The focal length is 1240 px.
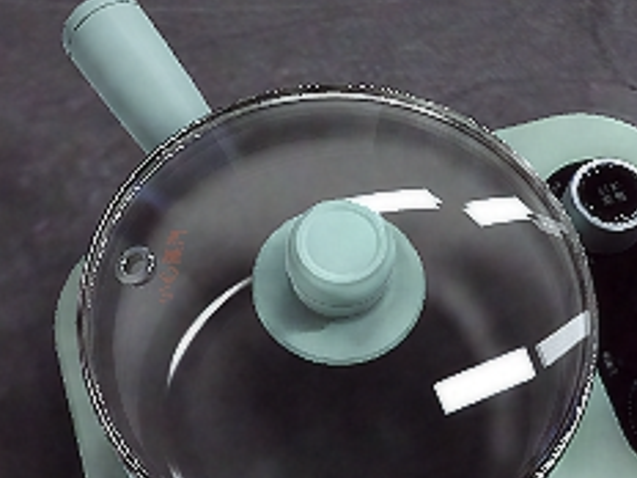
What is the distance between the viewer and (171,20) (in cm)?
60.0

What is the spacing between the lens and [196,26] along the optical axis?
598 mm

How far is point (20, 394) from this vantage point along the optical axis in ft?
1.68

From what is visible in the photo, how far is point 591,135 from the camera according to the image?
507mm

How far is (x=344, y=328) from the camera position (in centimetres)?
34.9

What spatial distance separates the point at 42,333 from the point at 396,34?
0.722 ft

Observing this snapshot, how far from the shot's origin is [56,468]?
499mm

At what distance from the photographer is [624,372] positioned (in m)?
0.46

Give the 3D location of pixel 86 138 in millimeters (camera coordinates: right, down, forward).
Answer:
(-106, -46, 569)

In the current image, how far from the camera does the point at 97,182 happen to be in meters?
0.56

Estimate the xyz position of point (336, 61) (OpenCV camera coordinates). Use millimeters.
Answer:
(9, -84, 590)
